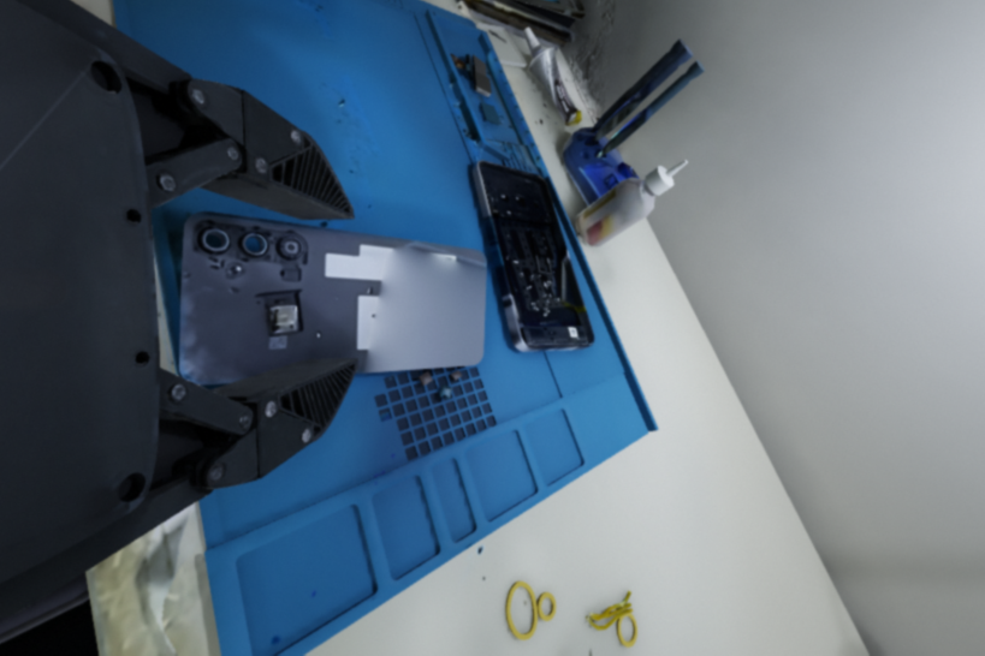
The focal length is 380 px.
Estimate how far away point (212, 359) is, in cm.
16.2
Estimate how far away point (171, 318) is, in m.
0.170
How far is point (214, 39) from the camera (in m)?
0.234
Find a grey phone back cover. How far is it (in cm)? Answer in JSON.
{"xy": [383, 314], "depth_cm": 20.5}
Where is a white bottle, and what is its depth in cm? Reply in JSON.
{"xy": [621, 210], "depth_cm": 33.0}
